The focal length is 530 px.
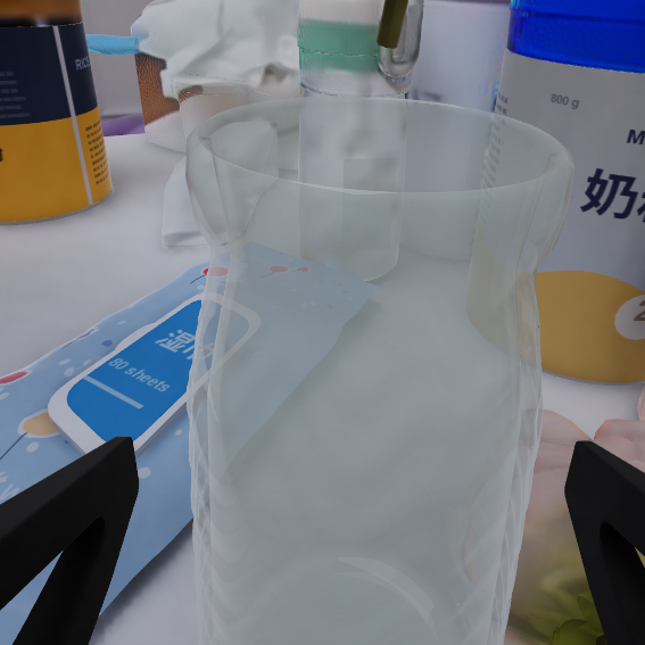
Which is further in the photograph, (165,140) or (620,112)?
(165,140)

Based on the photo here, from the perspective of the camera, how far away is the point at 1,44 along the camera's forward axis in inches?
13.95

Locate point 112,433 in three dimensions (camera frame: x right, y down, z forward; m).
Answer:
(-0.078, 0.040, 0.213)

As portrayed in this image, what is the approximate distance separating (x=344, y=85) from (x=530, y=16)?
0.10 metres

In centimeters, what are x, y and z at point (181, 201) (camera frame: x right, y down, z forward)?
(-11.3, -10.1, 43.2)

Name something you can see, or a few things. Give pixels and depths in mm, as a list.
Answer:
- translucent vase [396,346]: 65 mm

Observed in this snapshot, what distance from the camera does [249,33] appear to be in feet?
1.60

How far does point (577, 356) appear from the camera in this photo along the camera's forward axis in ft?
0.86

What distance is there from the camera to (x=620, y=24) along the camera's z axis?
0.599 feet

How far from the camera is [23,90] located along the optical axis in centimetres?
37.5

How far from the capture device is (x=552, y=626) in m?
0.14

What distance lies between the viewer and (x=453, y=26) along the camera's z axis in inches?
11.59

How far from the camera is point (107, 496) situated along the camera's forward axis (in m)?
0.10

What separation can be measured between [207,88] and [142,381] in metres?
0.36

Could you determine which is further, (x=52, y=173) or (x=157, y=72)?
(x=157, y=72)

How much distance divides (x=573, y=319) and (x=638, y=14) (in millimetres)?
136

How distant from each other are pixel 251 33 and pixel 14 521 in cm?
51.3
